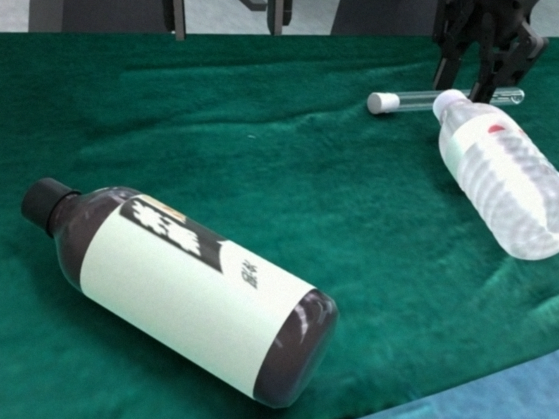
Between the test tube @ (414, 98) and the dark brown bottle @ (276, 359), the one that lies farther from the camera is the test tube.
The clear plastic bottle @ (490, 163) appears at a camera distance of 56.8 centimetres.
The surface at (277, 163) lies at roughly 59.8 centimetres from the camera.
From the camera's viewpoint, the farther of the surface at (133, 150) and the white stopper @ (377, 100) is the white stopper @ (377, 100).
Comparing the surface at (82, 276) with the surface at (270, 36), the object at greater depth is the surface at (270, 36).
